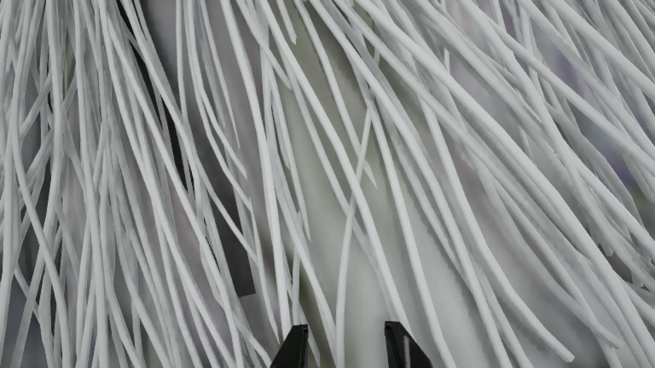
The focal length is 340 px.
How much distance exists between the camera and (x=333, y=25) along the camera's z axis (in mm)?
134

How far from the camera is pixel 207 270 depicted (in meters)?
0.172

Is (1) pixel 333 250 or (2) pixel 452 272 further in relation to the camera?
(1) pixel 333 250

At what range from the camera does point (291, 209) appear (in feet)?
0.510

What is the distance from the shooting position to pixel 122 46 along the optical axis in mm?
183

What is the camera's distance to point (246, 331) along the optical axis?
0.171 metres

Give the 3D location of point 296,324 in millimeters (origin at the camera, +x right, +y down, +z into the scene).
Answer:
(-15, 67, 162)

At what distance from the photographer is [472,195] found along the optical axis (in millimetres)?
135

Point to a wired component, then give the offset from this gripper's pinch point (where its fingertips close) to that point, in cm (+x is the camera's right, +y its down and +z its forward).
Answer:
(340,358), offset (-0.2, 1.2, 0.5)

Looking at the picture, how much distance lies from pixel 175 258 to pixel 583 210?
0.194m

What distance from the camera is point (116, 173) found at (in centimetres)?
19.1

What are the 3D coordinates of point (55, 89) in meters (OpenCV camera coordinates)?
(-0.134, -0.047, 0.167)

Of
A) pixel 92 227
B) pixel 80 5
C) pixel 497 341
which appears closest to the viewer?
pixel 497 341

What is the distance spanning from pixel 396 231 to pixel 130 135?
0.444 feet

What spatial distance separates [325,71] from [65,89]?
167mm

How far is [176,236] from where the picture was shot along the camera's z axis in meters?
0.177

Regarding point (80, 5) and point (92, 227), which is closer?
point (92, 227)

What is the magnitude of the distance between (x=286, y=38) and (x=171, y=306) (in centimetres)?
14.3
